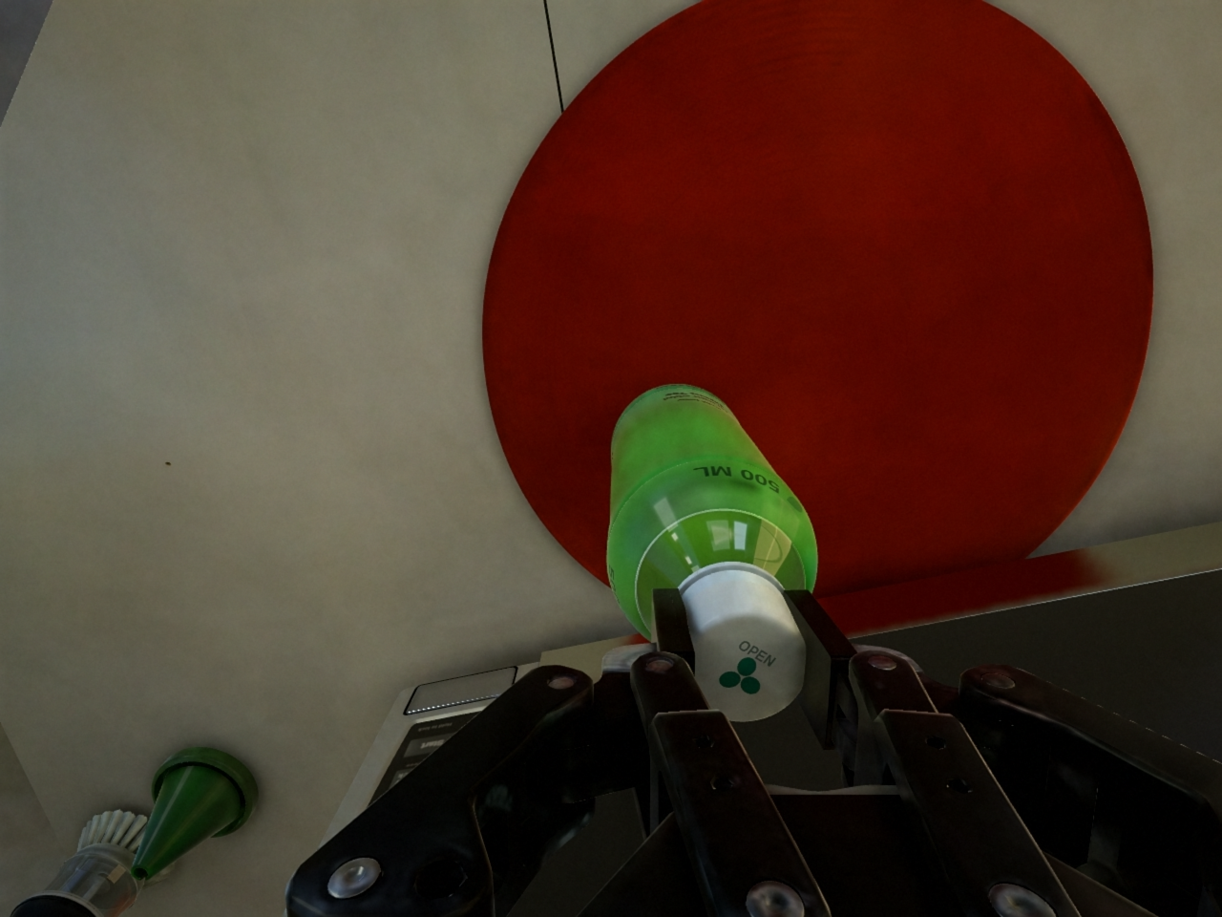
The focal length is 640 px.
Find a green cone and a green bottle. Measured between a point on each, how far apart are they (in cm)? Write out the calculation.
Green cone: pixel (202, 797), depth: about 42.5 cm
Green bottle: pixel (701, 498), depth: about 18.1 cm
Gap across the image: about 36.5 cm
Depth gap = 42.5 - 18.1 = 24.4 cm
Straight-line distance = sqrt(gap across the image^2 + depth gap^2) = sqrt(36.5^2 + 24.4^2) = 43.9 cm
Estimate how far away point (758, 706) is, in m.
0.149
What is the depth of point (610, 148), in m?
0.334
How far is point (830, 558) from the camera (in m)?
0.396
